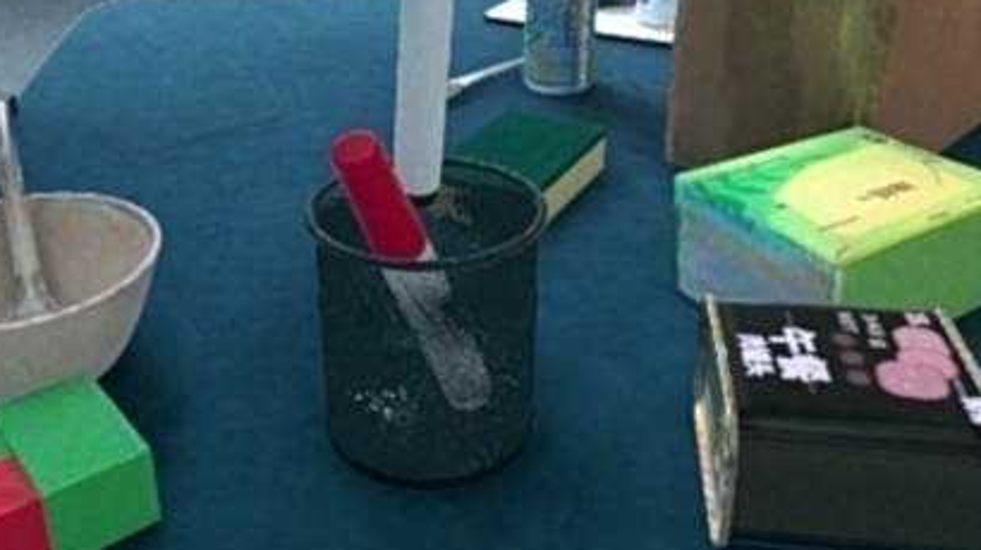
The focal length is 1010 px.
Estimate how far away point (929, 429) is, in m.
0.32
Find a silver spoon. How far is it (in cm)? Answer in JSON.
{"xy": [8, 161], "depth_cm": 47.8}
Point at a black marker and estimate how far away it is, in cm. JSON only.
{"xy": [422, 39], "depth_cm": 33.1}
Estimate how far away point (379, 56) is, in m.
0.86
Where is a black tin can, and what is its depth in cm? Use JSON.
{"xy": [790, 441], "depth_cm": 32.1}
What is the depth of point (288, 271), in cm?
52.3
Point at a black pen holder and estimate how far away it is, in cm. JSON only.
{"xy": [379, 438], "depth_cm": 36.9}
